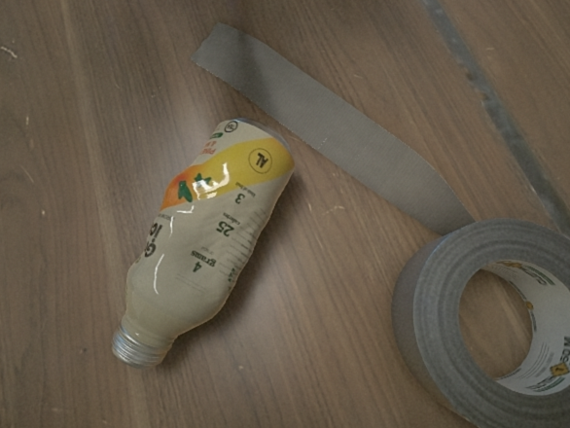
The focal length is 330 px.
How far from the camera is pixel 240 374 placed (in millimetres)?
244

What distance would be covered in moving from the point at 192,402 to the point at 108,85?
11.15 inches

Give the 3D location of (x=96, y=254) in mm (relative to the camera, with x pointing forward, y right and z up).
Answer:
(269, -151, -32)

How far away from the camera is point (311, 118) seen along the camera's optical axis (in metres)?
0.290

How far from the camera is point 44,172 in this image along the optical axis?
289mm

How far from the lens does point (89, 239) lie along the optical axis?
273 mm

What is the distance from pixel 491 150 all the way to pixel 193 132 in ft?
0.867

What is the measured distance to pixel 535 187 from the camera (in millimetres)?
278

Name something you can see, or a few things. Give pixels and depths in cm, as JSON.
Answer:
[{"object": "bottle", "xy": [207, 264], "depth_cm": 21.3}, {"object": "grey duct tape", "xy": [440, 271], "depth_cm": 21.1}]

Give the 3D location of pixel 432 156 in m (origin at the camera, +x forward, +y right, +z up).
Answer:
(0.287, 0.129, 0.051)

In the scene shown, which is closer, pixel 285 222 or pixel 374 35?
pixel 285 222

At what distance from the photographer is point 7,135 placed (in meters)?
0.299

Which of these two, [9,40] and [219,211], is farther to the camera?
[9,40]

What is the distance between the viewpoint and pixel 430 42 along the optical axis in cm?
32.0

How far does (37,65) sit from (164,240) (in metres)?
0.256

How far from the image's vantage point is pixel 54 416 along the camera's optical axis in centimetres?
23.9

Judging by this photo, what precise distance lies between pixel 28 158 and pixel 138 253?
13.6 cm
